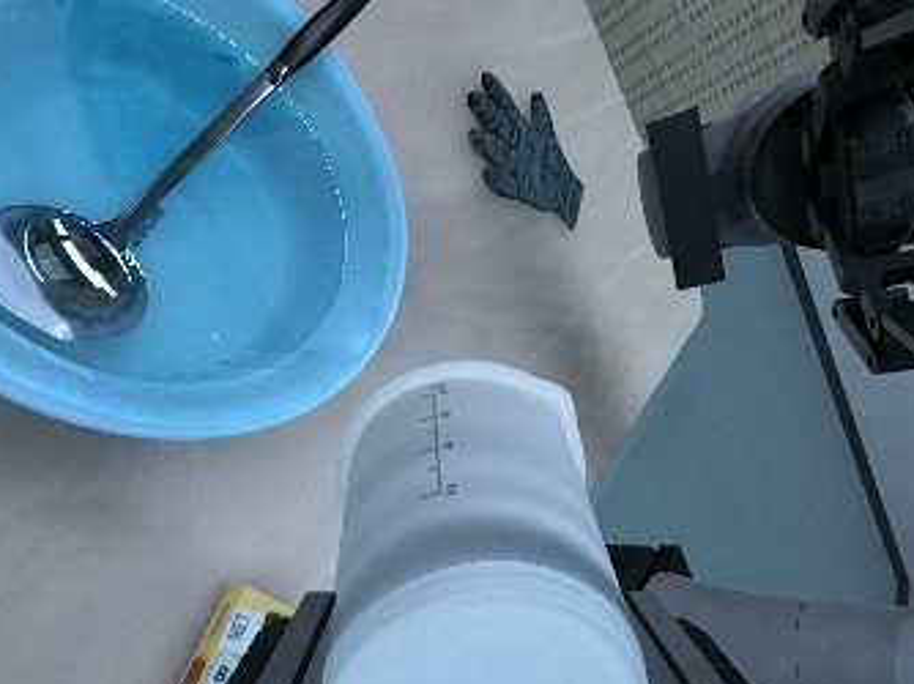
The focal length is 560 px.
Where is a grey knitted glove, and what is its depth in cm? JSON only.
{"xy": [540, 187], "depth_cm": 58.6}
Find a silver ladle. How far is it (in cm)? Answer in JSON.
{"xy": [231, 113], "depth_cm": 30.2}
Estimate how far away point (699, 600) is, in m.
0.555
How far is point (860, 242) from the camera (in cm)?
22.3
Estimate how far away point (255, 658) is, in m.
0.094
